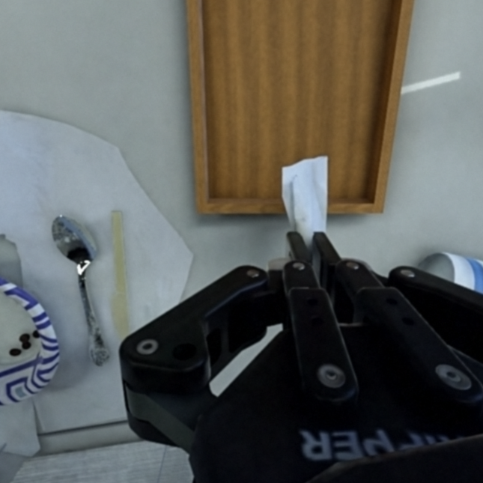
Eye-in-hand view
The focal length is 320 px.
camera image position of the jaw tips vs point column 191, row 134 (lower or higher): Lower.
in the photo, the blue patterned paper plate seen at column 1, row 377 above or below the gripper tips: Below.
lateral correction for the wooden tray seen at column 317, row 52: Right.
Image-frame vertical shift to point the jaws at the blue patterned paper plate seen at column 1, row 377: Down.
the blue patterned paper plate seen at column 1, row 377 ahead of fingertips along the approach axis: 0.09 m.
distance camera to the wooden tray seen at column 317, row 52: 0.23 m.
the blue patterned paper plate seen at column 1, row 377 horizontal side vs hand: Left.
